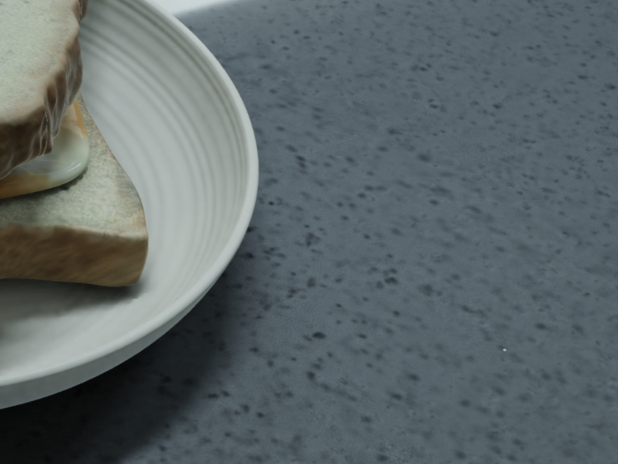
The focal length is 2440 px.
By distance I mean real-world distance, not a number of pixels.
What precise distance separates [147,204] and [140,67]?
1.95 inches

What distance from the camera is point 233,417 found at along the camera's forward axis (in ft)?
1.977

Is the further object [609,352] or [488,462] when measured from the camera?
[609,352]

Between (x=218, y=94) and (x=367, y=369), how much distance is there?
8.8 centimetres

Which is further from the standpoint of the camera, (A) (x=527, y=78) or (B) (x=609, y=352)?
(A) (x=527, y=78)

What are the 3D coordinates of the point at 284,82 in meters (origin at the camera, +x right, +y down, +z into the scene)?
(-0.007, -0.044, 0.714)

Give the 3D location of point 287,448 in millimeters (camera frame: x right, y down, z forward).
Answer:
(-5, 53, 597)

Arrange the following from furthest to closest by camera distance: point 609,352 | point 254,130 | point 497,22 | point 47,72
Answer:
1. point 497,22
2. point 254,130
3. point 609,352
4. point 47,72

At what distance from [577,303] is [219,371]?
10.5 cm

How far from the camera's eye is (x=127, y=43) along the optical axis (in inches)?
26.87

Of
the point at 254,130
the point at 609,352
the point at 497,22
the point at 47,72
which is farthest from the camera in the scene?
the point at 497,22

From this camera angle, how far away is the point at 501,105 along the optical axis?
722 mm

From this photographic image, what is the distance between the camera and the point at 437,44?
0.741 metres

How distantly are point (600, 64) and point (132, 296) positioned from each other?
0.650 feet

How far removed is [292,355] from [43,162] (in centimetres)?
8.0

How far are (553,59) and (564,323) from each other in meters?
0.122

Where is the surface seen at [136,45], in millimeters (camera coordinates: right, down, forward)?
(-48, -52, 681)

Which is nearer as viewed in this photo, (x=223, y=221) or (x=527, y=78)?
(x=223, y=221)

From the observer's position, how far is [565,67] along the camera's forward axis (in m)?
0.742

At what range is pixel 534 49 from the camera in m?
0.747

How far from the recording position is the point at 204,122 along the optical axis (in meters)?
0.659

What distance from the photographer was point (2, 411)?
1.941ft

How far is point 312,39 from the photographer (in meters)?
0.733
